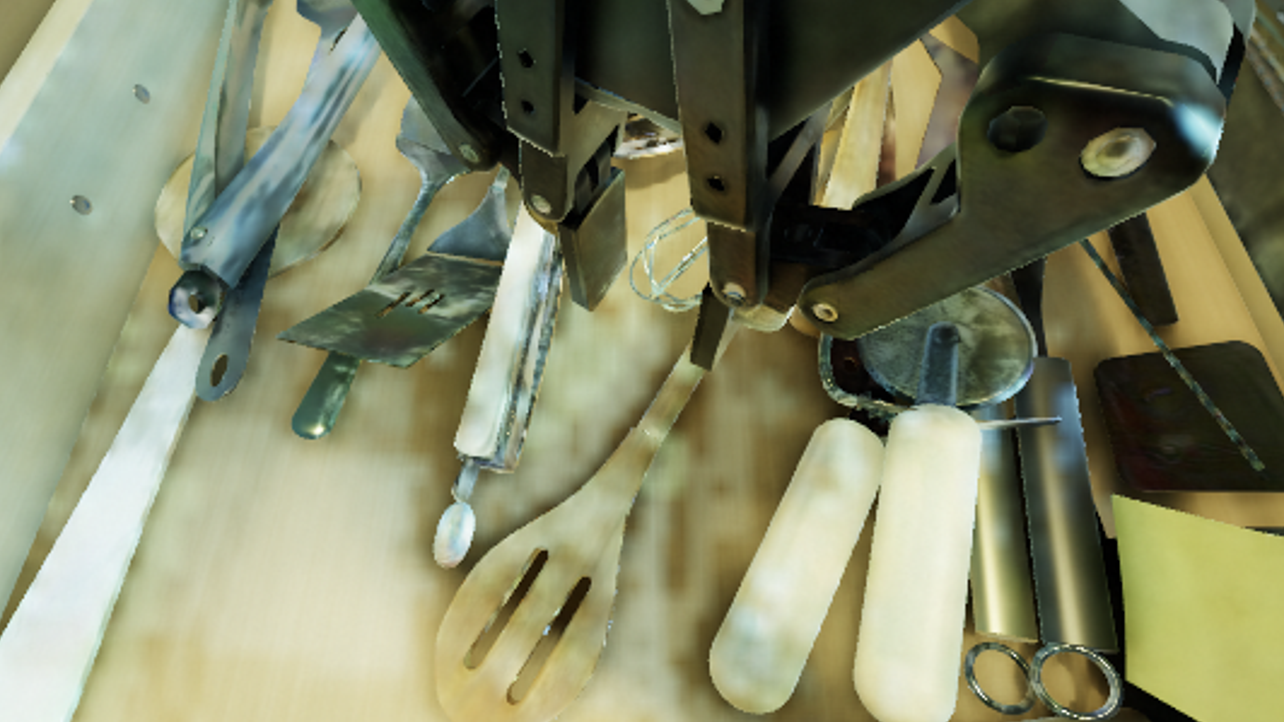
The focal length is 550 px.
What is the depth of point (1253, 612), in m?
0.139
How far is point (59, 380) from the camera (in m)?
0.236
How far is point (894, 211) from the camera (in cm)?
10.3
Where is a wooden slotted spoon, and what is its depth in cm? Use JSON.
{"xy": [493, 711], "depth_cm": 18.3}
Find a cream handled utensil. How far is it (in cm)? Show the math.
Pixel: (802, 571)
Edges: (744, 712), (865, 367)
Span in the image = sqrt((865 - 744)**2 + (712 - 367)**2) = 366 px
Actual span ~ 13.8 cm
Depth = focal length * actual span / span in the image = 550 * 13.8 / 366 = 20.7 cm
